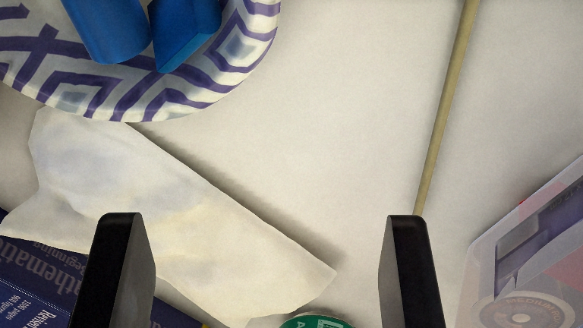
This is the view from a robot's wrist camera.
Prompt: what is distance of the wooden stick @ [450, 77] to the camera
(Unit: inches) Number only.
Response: 10.6

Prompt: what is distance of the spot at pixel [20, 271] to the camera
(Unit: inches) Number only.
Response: 15.1

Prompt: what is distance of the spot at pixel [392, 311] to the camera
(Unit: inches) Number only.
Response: 4.2

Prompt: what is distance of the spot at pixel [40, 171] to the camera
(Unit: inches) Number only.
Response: 13.7

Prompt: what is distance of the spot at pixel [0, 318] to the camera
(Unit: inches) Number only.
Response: 16.2

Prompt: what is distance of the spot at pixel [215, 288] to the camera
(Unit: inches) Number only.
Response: 15.3

